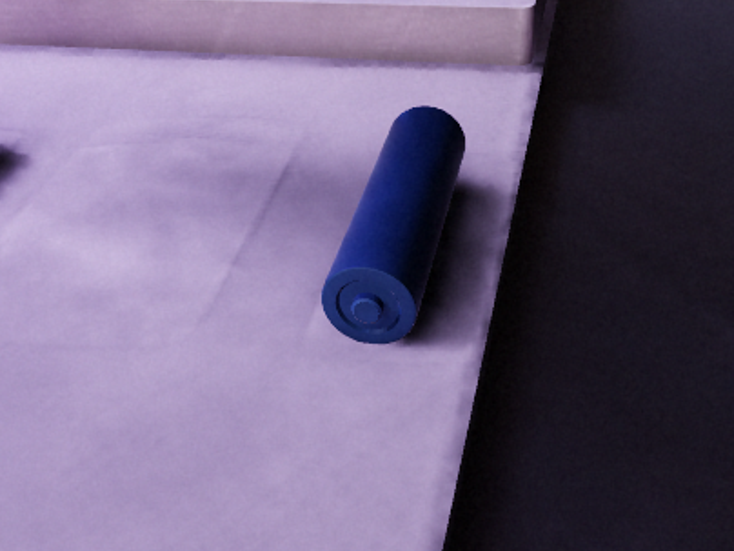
the blue cylinder at pixel 387,280 depth (cm) = 13
the spot at 578,317-the spot at 246,464 closer to camera = spot at 246,464
farther-by the spot at 507,115 vs the spot at 57,251 (cm) = 3
distance between the blue cylinder at pixel 387,280 and the spot at 507,115 (cm) = 8
depth of the spot at 189,311 (cm) = 15
the spot at 340,237 depth (from camera) (cm) = 16
camera depth of the spot at 273,215 (cm) = 17
